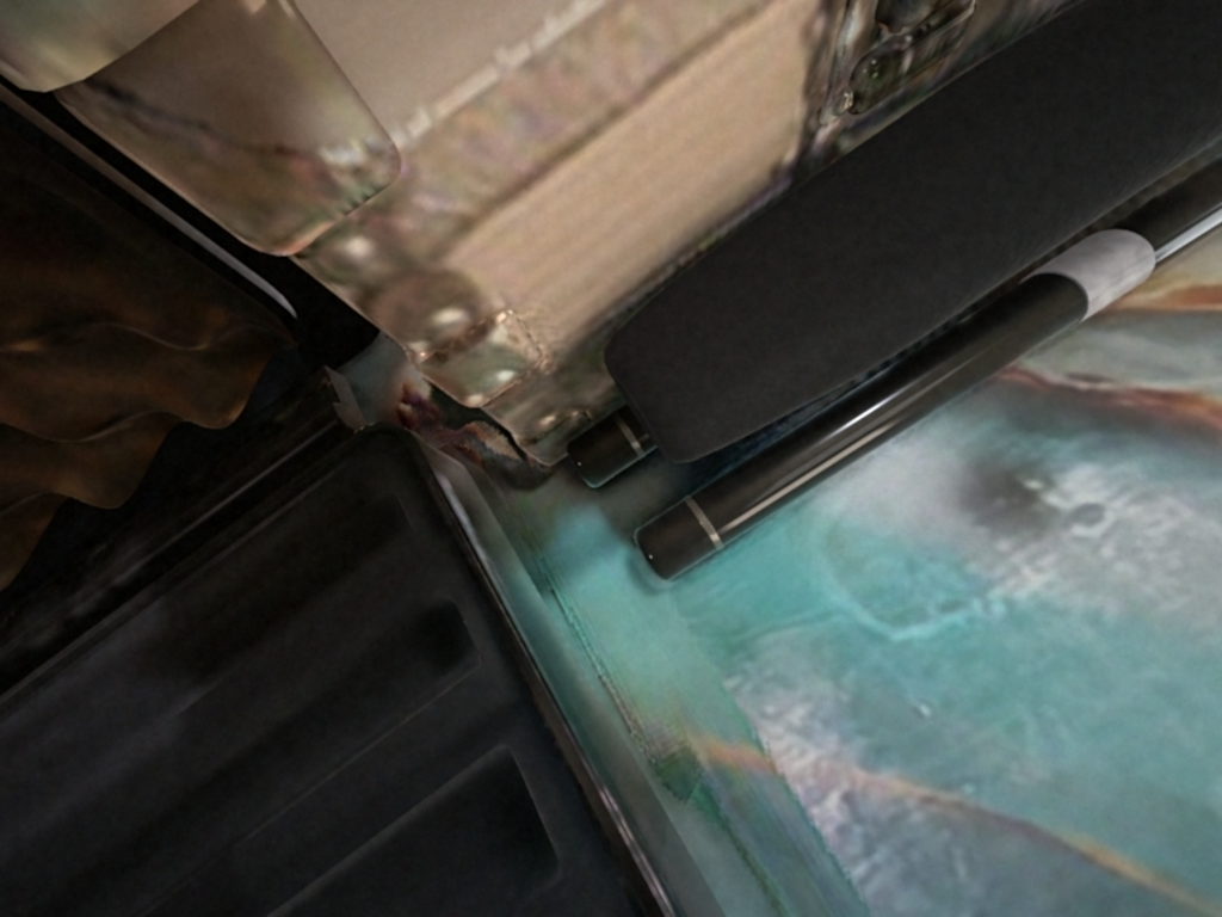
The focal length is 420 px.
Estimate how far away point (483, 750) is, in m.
0.109
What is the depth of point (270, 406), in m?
0.153
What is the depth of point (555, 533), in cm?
17.3
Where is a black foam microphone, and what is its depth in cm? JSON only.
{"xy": [952, 164], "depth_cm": 9.9}
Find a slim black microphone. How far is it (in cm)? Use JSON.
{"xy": [767, 474], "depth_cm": 13.9}
